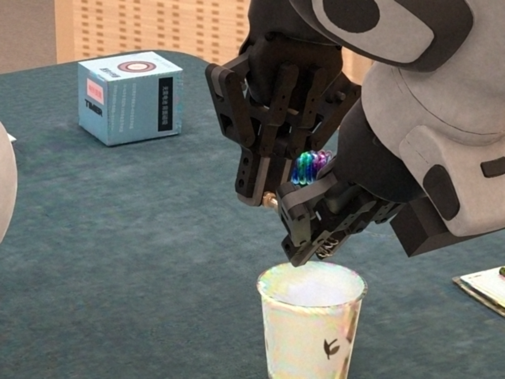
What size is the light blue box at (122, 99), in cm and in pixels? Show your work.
Physical size ≈ 11.2 cm
Edge pixels: (78, 106), (182, 90)
Size in the image = √((182 - 78)² + (106 - 90)²) = 105 px
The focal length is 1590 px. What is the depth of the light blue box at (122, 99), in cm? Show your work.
Depth = focal length × physical size / size in the image = 1590 × 11.2 / 105 = 169.6 cm
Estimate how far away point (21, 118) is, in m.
1.688
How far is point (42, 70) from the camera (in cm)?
184.3
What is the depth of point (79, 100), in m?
1.654
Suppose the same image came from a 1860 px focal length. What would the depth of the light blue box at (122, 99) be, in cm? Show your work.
Depth = focal length × physical size / size in the image = 1860 × 11.2 / 105 = 198.4 cm
